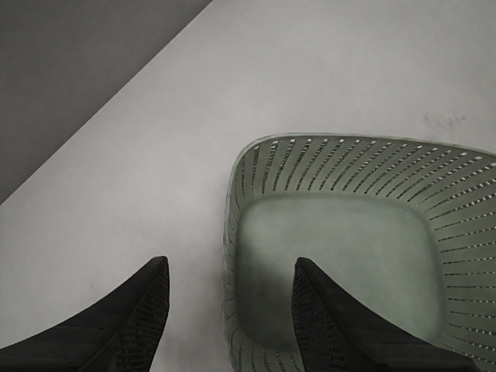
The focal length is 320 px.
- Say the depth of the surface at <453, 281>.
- 10.5 in.
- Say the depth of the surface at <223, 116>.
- 12.0 in.
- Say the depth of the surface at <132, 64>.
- 11.6 in.
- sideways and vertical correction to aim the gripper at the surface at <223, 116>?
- 0.4 in left / 1.8 in up.
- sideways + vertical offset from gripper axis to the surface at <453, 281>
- 7.2 in right / 3.3 in down.
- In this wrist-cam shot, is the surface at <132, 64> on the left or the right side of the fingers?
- Left.
